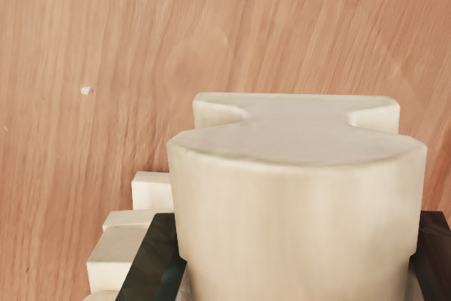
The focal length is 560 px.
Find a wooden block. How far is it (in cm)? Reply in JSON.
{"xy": [254, 219], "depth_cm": 6.5}
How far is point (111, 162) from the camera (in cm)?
30.0
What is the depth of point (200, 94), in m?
0.087
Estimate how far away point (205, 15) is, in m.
0.266
